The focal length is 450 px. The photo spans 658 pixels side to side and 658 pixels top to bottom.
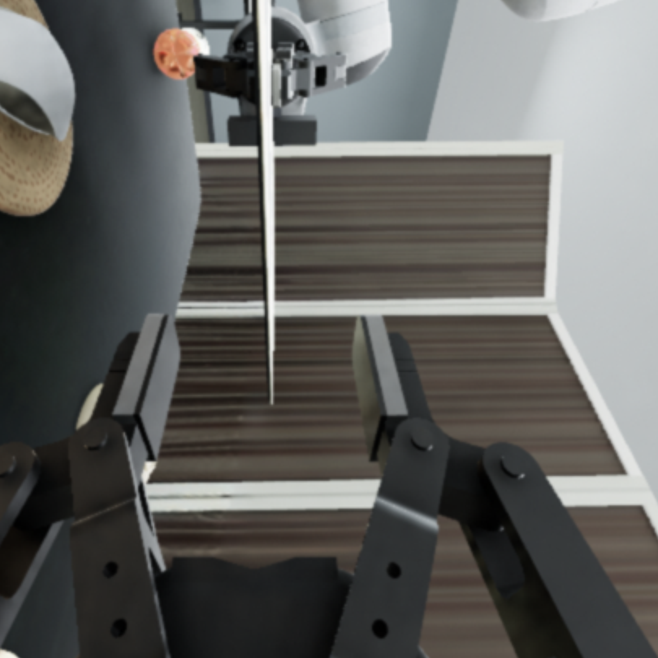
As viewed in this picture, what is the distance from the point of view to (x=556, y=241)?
1408 millimetres

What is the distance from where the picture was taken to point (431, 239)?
136.8cm

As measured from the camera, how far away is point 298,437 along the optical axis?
1135 mm

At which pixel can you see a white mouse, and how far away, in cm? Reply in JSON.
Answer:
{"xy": [38, 91], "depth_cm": 23.4}

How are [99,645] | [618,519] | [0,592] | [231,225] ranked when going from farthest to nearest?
[231,225], [618,519], [0,592], [99,645]

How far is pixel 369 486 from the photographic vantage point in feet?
3.549

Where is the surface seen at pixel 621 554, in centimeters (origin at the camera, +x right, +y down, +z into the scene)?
(60.2, 46.2, 107.2)

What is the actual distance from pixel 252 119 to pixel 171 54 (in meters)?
0.285

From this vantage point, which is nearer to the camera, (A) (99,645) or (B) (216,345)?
(A) (99,645)

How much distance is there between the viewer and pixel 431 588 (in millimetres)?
990

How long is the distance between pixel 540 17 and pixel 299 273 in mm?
923

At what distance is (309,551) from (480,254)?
939mm

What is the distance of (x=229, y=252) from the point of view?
1.300 m

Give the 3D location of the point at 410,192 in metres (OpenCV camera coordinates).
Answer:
(0.233, -0.411, 1.332)

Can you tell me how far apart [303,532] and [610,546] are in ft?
2.134

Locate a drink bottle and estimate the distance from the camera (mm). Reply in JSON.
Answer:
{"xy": [179, 67], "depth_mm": 599}

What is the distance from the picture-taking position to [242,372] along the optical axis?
1.222m

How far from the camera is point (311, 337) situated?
4.293ft

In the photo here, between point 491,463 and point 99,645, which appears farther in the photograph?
point 491,463
